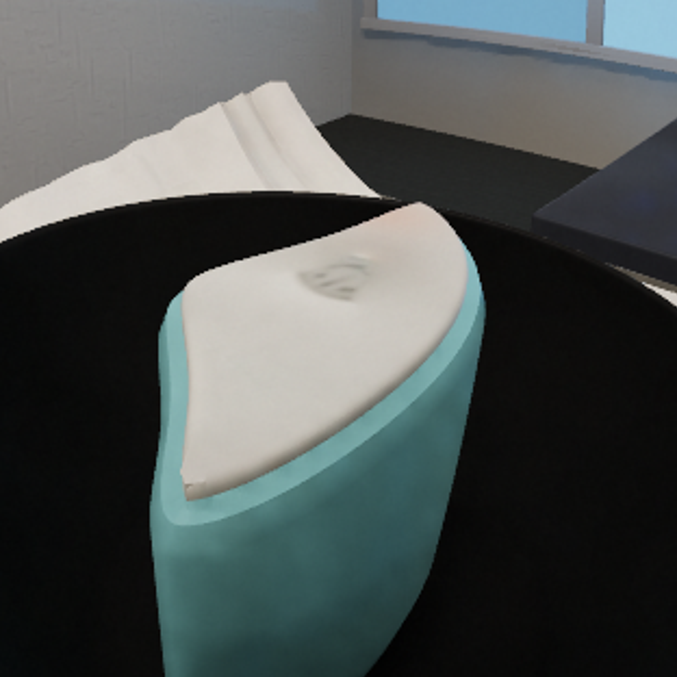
<question>Say the depth of the spot at column 235, row 205. Report lengths in centimeters. Just the number.</question>
<answer>18.8</answer>
<question>Is the spot at column 263, row 289 further back in the scene than the spot at column 87, row 526?</question>
<answer>no</answer>
<question>Is the spot at column 53, row 294 more than 7 cm from where the picture was taken?</question>
<answer>yes</answer>
<question>Guess how far the spot at column 432, row 456 is from the lens. Report lengths in centimeters. Just the number.</question>
<answer>11.1</answer>
<question>Give me the depth of the spot at column 250, row 534. Report lengths in centimeters. Just the number.</question>
<answer>7.9</answer>
<question>how far is the spot at column 250, row 534 from the spot at column 263, row 289 in real life
Report lengths in centimeters. Just the number.</question>
<answer>4.8</answer>
<question>How far into the scene is the spot at column 18, row 452, counting from the camera? Report lengths in centimeters. Just the number.</question>
<answer>15.3</answer>
